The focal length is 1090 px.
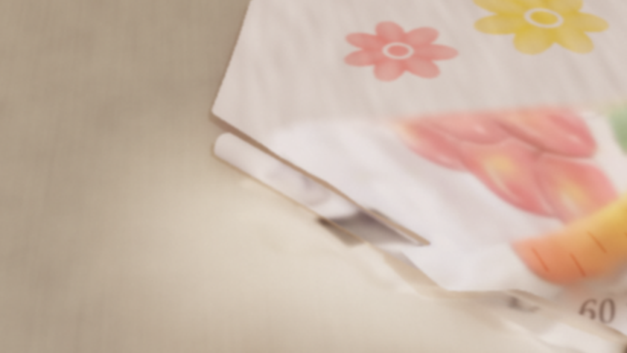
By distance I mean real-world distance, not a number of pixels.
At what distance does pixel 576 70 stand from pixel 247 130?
0.17m

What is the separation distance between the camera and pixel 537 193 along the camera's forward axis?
51.6 cm

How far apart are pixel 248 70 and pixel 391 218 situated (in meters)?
0.15

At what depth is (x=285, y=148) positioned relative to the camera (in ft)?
1.83

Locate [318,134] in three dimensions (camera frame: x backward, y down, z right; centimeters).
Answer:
(-56.5, -2.2, 0.2)

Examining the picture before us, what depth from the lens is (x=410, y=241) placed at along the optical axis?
1.690 ft

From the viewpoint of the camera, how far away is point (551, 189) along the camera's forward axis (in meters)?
0.52

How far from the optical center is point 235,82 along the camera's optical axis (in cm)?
60.9

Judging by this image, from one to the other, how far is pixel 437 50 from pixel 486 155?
9.3 centimetres

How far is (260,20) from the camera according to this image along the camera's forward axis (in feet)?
2.17

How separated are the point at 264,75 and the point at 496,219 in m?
0.17

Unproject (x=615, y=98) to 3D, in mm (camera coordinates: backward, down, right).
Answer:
(-562, -39, 147)

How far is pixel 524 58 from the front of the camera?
592mm

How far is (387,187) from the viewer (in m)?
0.53

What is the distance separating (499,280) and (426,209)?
0.170 ft

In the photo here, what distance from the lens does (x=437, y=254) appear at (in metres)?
0.50

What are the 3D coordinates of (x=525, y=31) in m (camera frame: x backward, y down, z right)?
(-0.612, -0.079, 0.114)

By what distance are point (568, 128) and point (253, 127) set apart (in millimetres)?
156
